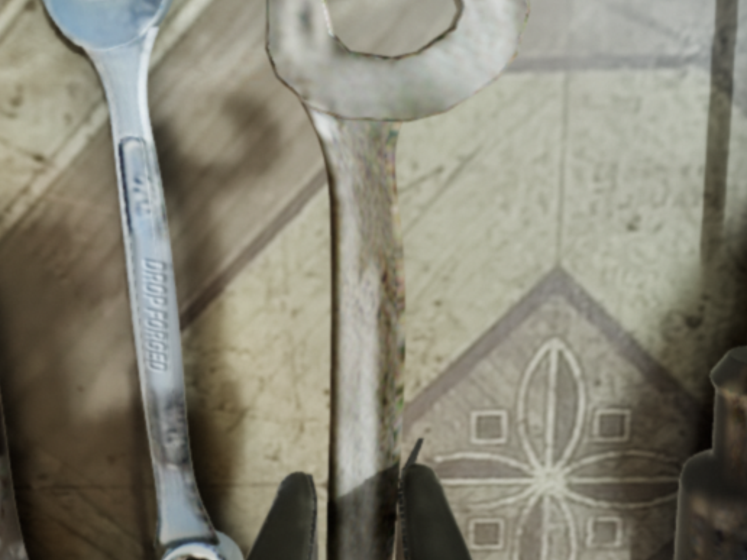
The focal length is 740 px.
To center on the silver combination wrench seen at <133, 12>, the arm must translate left.
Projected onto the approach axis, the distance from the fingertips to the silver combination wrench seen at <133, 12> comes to 10 cm.
